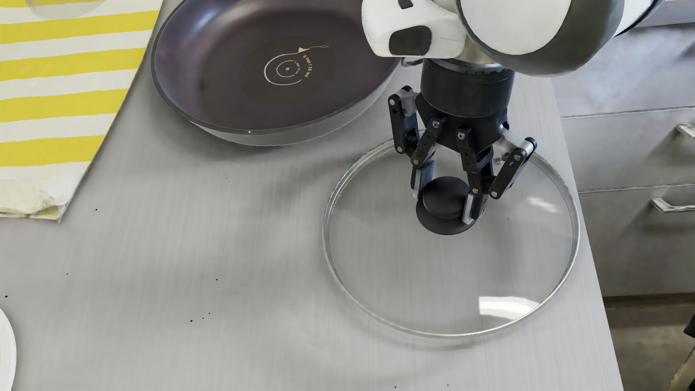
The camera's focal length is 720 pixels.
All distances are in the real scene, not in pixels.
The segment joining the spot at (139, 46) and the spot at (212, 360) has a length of 477 millimetres.
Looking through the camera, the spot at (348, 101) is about 848 millimetres away.
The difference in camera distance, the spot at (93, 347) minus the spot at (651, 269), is -761 millimetres.
